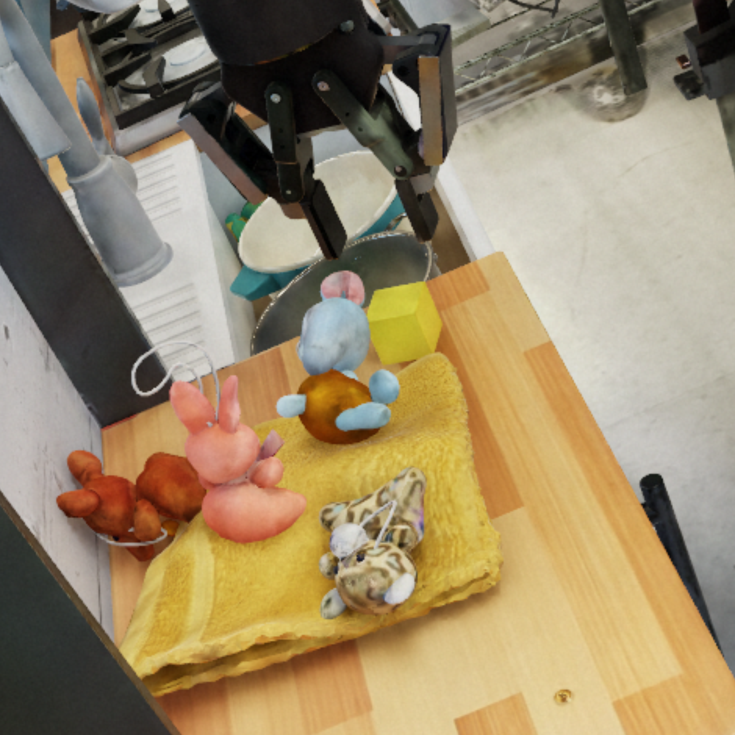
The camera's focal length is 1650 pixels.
the gray tapered cylinder at (x=138, y=236) depth from viewpoint (cm):
105.4
the pink toy at (x=254, y=465) depth from viewpoint (cm):
75.5
the light blue brown toy at (x=338, y=344) depth from viewpoint (cm):
80.0
the leopard print plush toy at (x=379, y=579) depth from viewpoint (cm):
68.3
the yellow cube at (x=408, y=321) depth from viewpoint (cm):
86.0
the reddish-brown plush toy at (x=122, y=501) depth from viewpoint (cm):
80.5
estimated depth of point (x=509, y=397) (cm):
81.8
